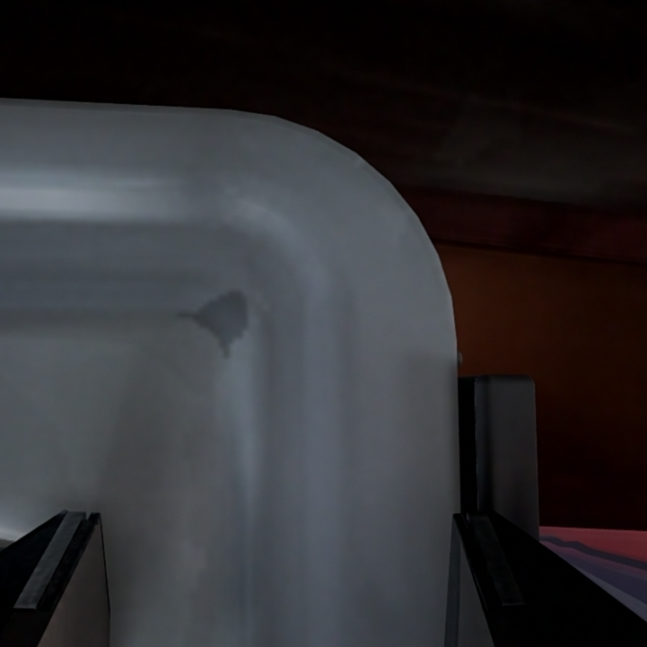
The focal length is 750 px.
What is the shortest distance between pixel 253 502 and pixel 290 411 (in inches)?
0.62

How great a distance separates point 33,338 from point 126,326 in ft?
0.044

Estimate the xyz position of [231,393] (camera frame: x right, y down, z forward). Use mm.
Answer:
(-15, 11, 118)

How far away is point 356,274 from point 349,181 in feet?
0.050

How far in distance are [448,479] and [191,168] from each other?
0.064m

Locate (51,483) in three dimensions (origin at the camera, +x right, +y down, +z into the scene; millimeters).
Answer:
(-40, 24, 111)

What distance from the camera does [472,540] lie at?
10.1 centimetres

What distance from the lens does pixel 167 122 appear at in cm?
11.8

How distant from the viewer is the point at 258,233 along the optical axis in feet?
0.408

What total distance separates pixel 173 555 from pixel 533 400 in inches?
2.46

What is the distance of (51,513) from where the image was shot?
0.111 meters

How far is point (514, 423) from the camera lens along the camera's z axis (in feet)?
0.396

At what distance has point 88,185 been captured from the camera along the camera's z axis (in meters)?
0.116

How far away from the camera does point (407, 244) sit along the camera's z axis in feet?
0.404

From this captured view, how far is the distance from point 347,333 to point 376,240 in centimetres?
1.6

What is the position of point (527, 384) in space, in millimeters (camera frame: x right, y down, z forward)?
(33, 10, 124)

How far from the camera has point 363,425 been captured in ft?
0.392

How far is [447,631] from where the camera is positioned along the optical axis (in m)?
0.111
